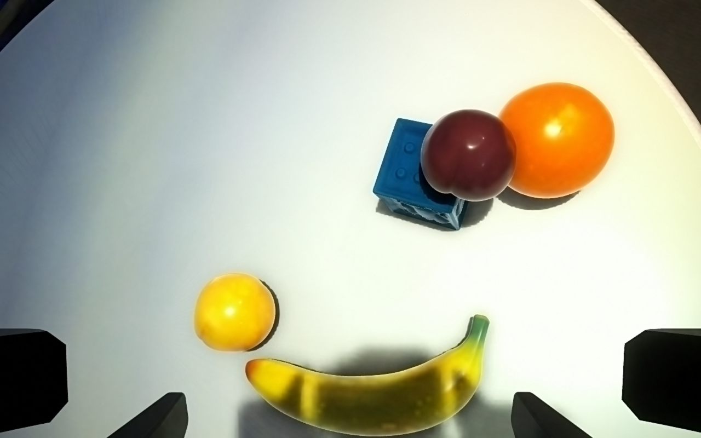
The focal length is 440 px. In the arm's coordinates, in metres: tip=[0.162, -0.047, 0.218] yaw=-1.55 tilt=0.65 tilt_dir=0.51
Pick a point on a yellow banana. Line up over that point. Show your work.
Yellow banana: at (388, 403)
Going straight down, the gripper lands at: (441, 364)
Offset right in the picture ≈ -0.034 m
Offset up in the picture ≈ -0.024 m
Picture right, in the arm's axes = (cos(yaw), sin(yaw)) = (cos(-1.55), sin(-1.55)) = (0.021, -1.000)
Picture up, in the arm's axes = (-sin(yaw), cos(yaw)) = (1.000, 0.021)
Move = offset right × picture right + offset up × picture up = -0.034 × (0.021, -1.000) + (-0.024) × (1.000, 0.021) = (-0.025, 0.033) m
Target = tip + move = (0.162, -0.047) + (-0.025, 0.033) = (0.137, -0.014) m
Length of the move = √((-0.025)² + 0.033²) = 0.041 m
Lined up before moving (within 0.02 m)? 0.041 ≥ 0.02, so no
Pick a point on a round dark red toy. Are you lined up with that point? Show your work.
Round dark red toy: at (452, 151)
Going straight down, the gripper lands at: (441, 364)
Offset right in the picture ≈ 0.020 m
Offset up in the picture ≈ 0.112 m
Picture right, in the arm's axes = (cos(yaw), sin(yaw)) = (cos(-1.55), sin(-1.55)) = (0.021, -1.000)
Picture up, in the arm's axes = (-sin(yaw), cos(yaw)) = (1.000, 0.021)
Move = offset right × picture right + offset up × picture up = 0.020 × (0.021, -1.000) + 0.112 × (1.000, 0.021) = (0.112, -0.018) m
Target = tip + move = (0.162, -0.047) + (0.112, -0.018) = (0.274, -0.065) m
Length of the move = √(0.112² + (-0.018)²) = 0.113 m
Lined up (within 0.02 m)? 0.113 ≥ 0.02, so no
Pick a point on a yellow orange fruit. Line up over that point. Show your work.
Yellow orange fruit: at (234, 321)
Going straight down, the gripper lands at: (441, 364)
Offset right in the picture ≈ -0.139 m
Offset up in the picture ≈ 0.026 m
Picture right, in the arm's axes = (cos(yaw), sin(yaw)) = (cos(-1.55), sin(-1.55)) = (0.021, -1.000)
Picture up, in the arm's axes = (-sin(yaw), cos(yaw)) = (1.000, 0.021)
Move = offset right × picture right + offset up × picture up = -0.139 × (0.021, -1.000) + 0.026 × (1.000, 0.021) = (0.023, 0.140) m
Target = tip + move = (0.162, -0.047) + (0.023, 0.140) = (0.185, 0.093) m
Length of the move = √(0.023² + 0.140²) = 0.142 m
Lined up before moving (within 0.02 m)? 0.142 ≥ 0.02, so no
